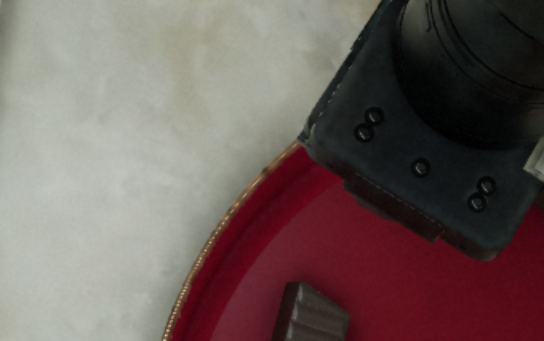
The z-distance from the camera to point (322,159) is 84.8 centimetres.
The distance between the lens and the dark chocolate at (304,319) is 98.1 centimetres.
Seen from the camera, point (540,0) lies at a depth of 71.7 centimetres.
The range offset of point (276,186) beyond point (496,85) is 19.4 centimetres.
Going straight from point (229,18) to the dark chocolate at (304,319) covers 11.1 centimetres.
